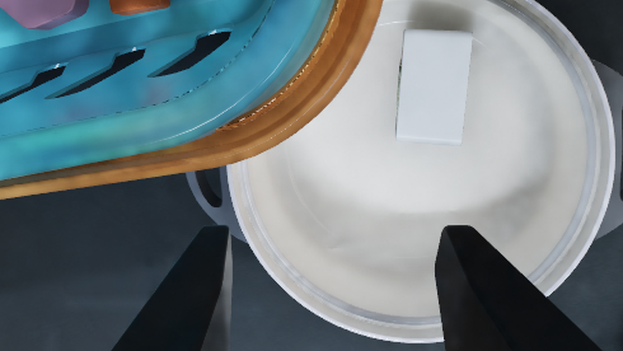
1. Please compare the spot at pixel (73, 143) and the white block located at (427, 96) and say which is nearer to the camera. Use a full sentence.
From the camera's viewpoint, the closer of the spot at pixel (73, 143) and the white block located at (427, 96) is the spot at pixel (73, 143).
2. 100 millimetres: is the spot at pixel (350, 125) farther than that from the camera? (yes/no)
yes
3. Judge whether the spot at pixel (417, 270) lies more than 100 millimetres away from the camera. (yes/no)
yes
4. Estimate the camera's range to the spot at pixel (495, 60). Answer in mm. Use a full sentence.
Seen from the camera, the spot at pixel (495, 60) lies at a depth of 244 millimetres.
5. Quick one: depth of the spot at pixel (497, 15)? Answer in mm. Use a full sentence.
The distance from the camera to the spot at pixel (497, 15) is 214 millimetres.
